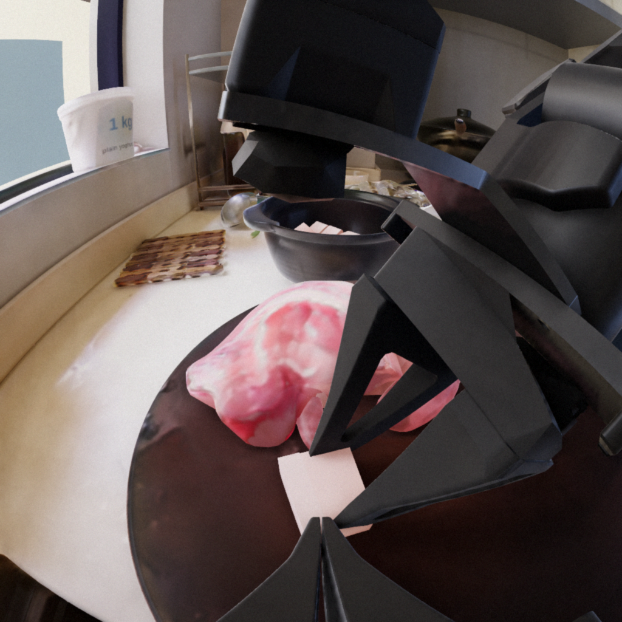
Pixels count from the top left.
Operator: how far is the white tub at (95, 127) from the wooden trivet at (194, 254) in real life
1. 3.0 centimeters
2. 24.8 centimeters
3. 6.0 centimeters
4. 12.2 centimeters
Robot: 2
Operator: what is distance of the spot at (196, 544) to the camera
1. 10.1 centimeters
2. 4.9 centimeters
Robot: 1
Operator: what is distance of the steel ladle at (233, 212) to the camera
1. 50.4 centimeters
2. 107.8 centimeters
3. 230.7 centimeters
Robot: 1
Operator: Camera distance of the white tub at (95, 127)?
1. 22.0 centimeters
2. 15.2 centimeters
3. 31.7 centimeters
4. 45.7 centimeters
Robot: 3
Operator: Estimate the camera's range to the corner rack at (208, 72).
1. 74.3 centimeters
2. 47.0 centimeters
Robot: 2
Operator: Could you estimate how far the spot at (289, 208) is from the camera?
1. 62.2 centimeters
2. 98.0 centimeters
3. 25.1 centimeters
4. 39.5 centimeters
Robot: 4
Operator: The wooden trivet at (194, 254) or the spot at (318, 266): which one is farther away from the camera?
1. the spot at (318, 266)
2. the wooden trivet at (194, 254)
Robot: 2
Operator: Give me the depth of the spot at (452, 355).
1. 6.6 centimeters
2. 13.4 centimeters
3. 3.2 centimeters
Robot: 1
